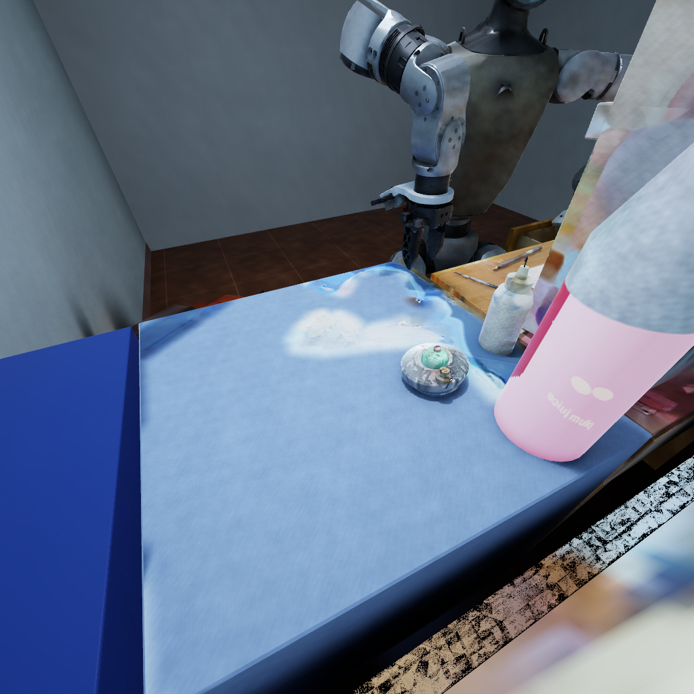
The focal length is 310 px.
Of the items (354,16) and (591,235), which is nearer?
(591,235)

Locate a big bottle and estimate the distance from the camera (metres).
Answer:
(636, 307), 0.195 metres

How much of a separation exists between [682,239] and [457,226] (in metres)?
0.656

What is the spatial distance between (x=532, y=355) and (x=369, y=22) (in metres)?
0.445

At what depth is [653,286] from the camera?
0.185 metres

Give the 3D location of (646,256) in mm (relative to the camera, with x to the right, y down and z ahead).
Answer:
(175, -53, 184)

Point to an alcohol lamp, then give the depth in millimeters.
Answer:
[423, 376], 347 millimeters

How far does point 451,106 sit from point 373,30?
146mm

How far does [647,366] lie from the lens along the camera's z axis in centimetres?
21.3

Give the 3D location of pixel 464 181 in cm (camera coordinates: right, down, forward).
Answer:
(25.0, -35.3, 66.8)

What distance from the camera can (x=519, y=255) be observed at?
25.92 inches

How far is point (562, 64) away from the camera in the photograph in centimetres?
55.3

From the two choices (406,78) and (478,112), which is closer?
(406,78)

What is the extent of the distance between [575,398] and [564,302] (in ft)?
0.254

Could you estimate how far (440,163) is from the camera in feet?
1.333

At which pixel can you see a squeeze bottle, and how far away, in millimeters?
(504, 329), 383 millimeters

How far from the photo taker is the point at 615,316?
205mm

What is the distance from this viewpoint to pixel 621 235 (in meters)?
0.195

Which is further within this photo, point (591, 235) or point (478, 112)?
point (478, 112)

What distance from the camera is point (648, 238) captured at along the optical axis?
18.3 centimetres
